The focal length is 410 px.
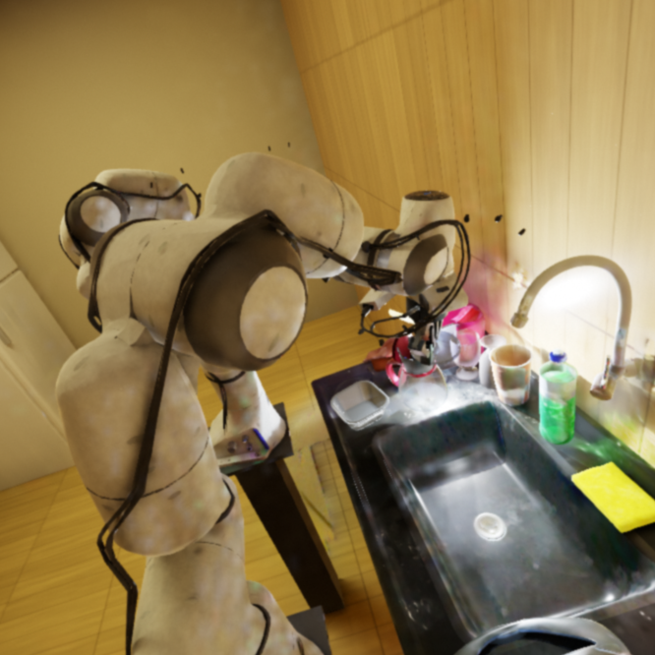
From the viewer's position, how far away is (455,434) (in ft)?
3.399

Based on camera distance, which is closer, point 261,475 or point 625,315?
point 625,315

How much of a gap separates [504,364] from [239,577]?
2.597 feet

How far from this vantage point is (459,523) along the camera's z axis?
0.899 metres

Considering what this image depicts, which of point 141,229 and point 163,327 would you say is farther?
point 141,229

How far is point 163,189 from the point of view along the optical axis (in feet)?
2.726

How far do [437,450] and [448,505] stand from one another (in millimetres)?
134

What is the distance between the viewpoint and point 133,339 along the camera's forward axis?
295 millimetres

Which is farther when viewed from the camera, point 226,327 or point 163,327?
point 163,327

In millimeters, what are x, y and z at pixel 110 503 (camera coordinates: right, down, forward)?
(-171, 137, 303)

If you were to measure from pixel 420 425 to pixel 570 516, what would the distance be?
328 mm

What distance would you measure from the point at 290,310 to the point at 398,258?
0.354 meters

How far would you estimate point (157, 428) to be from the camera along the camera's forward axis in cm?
29.1

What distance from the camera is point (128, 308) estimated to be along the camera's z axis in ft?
0.999

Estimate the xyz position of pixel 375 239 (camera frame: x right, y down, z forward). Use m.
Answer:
(0.067, -0.135, 0.635)

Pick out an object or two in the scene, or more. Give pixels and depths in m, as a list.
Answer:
- yellow sponge (620, 509): 0.731 m
- metal tap (618, 369): 0.700 m
- glass coffee jug (419, 398): 1.015 m
- rectangular container (367, 407): 1.095 m
- black kitchen sink (480, 453): 1.029 m
- green dish soap bottle (551, 387): 0.808 m

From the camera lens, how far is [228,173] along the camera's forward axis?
34.5cm

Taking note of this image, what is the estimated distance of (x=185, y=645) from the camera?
34.2cm
